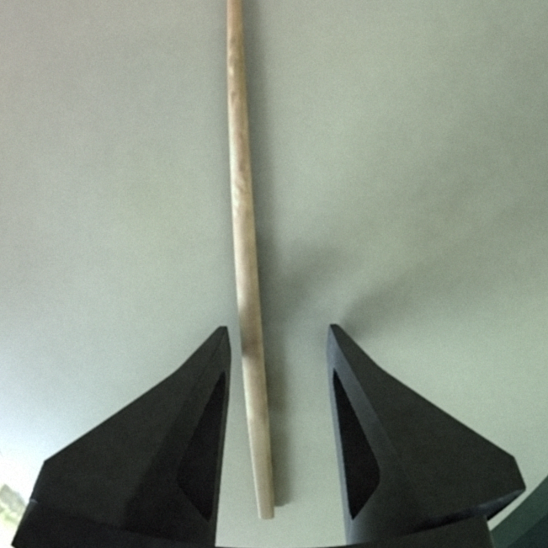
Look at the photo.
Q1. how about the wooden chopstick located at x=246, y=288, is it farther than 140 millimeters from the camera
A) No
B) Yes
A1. A

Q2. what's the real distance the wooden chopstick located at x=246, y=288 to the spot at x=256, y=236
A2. 17 millimeters

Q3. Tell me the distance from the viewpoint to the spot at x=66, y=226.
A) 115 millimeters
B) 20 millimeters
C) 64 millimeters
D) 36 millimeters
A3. A

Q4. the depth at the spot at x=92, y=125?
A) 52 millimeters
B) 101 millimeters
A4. B

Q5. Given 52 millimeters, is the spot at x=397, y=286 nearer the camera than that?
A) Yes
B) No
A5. B

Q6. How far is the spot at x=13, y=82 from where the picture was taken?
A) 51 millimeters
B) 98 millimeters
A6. B

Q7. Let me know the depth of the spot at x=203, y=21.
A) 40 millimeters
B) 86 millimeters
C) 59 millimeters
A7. B

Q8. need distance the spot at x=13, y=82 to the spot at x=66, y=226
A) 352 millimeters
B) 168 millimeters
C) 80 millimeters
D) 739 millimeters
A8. C

